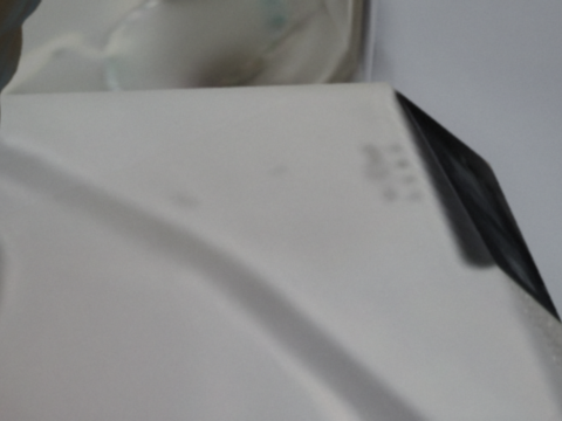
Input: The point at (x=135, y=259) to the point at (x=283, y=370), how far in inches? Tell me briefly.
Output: Close to 1.9 inches.
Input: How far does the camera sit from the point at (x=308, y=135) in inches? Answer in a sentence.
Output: The depth is 25.2 inches.
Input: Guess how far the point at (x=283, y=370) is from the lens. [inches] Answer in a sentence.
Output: The depth is 22.7 inches.
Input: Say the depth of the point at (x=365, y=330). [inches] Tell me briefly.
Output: About 23.2 inches from the camera.
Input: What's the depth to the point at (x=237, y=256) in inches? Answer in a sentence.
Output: That's 23.9 inches.
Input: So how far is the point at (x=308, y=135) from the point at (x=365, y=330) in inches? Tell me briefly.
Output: Just about 2.7 inches.
